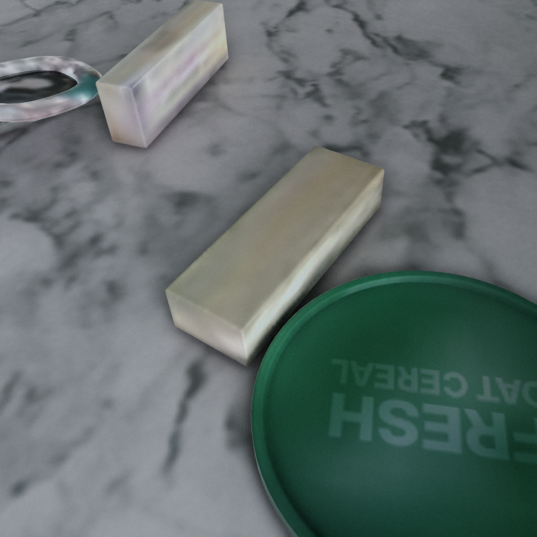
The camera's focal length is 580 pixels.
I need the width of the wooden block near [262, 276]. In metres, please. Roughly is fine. About 0.03 metres.
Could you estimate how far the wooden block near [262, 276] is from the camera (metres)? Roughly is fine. The camera is 0.15 metres from the wooden block near [262, 276].
